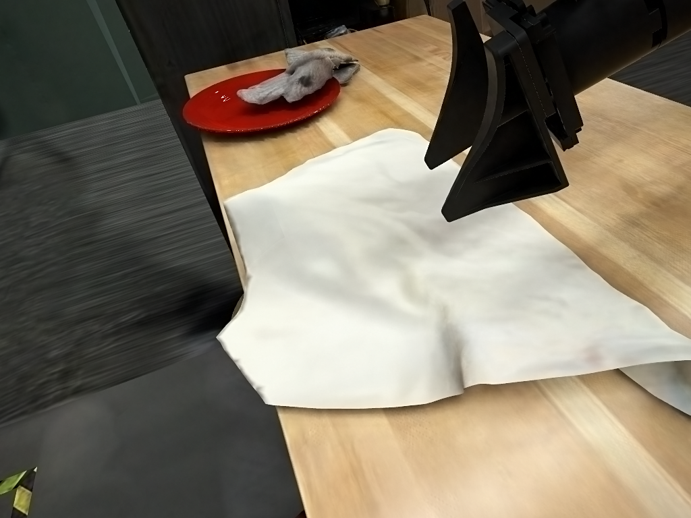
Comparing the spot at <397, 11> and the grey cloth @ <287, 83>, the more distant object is the spot at <397, 11>.
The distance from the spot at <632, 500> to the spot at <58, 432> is 1.781 meters.
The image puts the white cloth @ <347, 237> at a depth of 0.371 meters.
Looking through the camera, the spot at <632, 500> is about 0.233 meters away.
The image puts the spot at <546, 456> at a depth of 0.255 meters.
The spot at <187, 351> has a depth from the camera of 1.685 meters.
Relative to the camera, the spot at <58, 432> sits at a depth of 1.492 meters.
